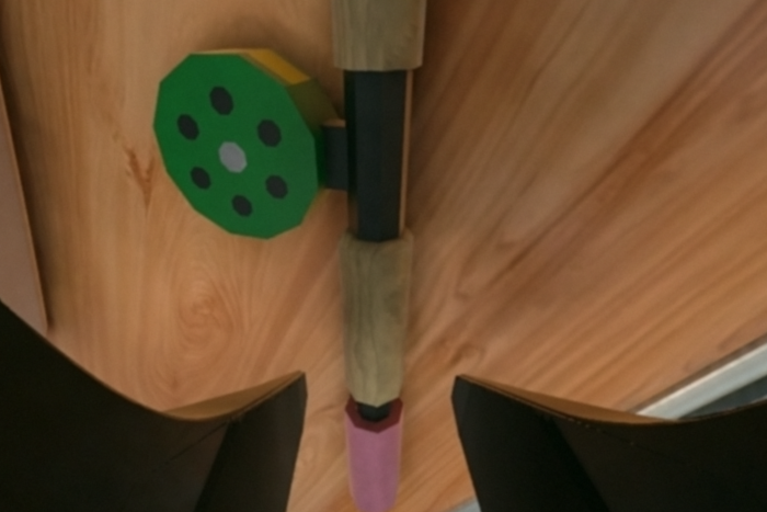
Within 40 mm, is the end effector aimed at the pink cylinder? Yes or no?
No.
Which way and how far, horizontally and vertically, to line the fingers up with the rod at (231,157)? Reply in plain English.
43 mm left and 61 mm up to line up with the rod.
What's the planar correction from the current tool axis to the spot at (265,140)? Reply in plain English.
Move 31 mm left and 67 mm up.
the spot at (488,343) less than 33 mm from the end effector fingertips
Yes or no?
No.
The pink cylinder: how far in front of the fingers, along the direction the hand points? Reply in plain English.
10 mm along the approach axis.
